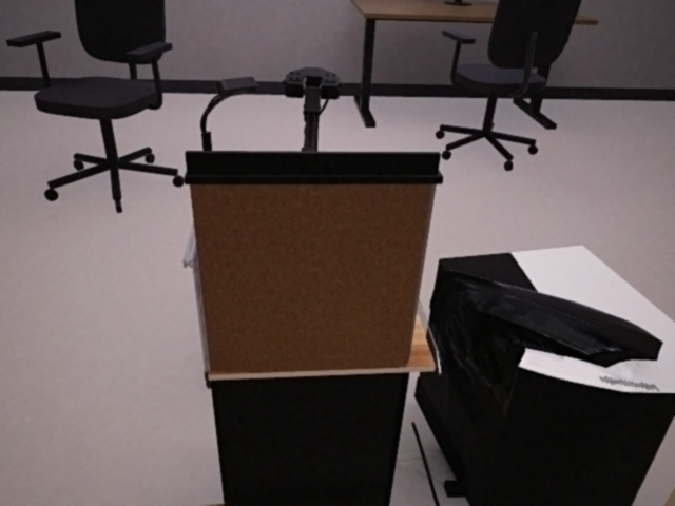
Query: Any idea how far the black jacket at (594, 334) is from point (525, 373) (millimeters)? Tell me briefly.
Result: Going straight from the black jacket at (594, 334) to point (525, 373) covers 166 millimetres.
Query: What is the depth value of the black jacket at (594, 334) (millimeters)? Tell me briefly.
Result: In camera coordinates, the black jacket at (594, 334) has a depth of 1079 millimetres.
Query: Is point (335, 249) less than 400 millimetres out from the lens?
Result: No
